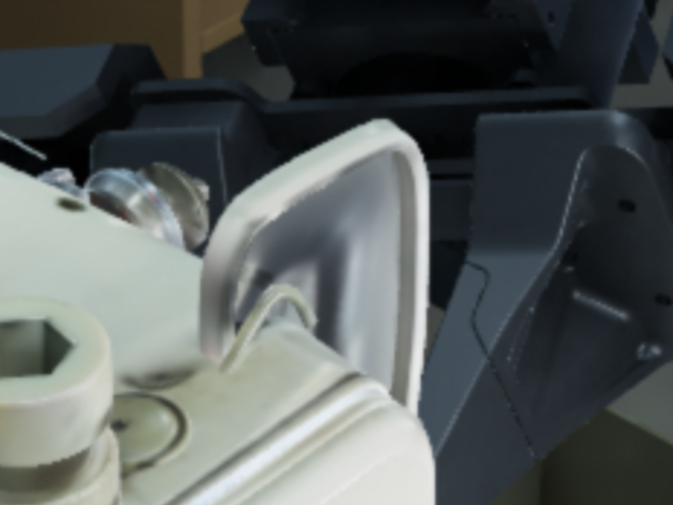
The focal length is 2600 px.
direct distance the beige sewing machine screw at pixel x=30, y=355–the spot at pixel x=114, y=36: 1817mm
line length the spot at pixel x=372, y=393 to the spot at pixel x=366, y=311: 27mm
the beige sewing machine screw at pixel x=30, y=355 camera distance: 286mm
